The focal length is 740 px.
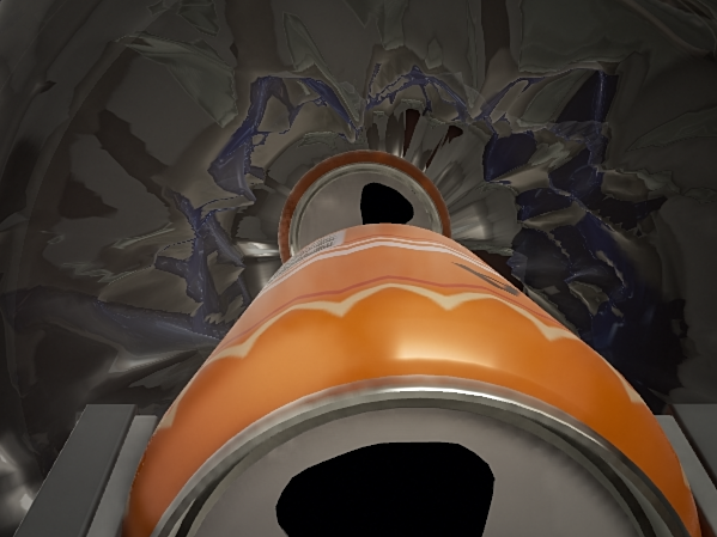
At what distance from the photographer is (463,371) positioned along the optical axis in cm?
7.0

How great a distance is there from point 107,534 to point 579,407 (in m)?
0.05

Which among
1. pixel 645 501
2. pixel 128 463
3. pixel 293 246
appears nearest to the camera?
pixel 645 501

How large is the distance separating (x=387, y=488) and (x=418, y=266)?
9.4 centimetres

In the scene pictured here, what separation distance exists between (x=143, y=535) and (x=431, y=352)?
1.37 inches

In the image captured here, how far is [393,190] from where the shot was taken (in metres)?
0.37

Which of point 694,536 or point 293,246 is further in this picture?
point 293,246

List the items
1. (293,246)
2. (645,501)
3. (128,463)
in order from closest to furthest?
1. (645,501)
2. (128,463)
3. (293,246)

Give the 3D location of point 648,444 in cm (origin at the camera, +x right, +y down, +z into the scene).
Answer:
(2.9, 1.8, 7.5)

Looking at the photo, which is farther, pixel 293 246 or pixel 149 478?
pixel 293 246

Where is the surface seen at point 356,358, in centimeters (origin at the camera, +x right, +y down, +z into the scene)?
(0.0, 0.9, 7.2)

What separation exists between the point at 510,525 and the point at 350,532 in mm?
94

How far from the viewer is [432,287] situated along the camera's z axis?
3.22 inches

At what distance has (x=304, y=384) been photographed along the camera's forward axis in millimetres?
71

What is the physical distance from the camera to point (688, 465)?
0.09m

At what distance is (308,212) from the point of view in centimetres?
26.8

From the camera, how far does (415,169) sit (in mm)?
276

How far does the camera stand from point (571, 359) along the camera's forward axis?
0.08 meters

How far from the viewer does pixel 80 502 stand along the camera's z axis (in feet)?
0.27

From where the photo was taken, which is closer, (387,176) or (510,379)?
(510,379)

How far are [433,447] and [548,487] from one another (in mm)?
108

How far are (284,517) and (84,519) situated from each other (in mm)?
75

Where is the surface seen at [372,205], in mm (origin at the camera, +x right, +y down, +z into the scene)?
(7, -32, 369)
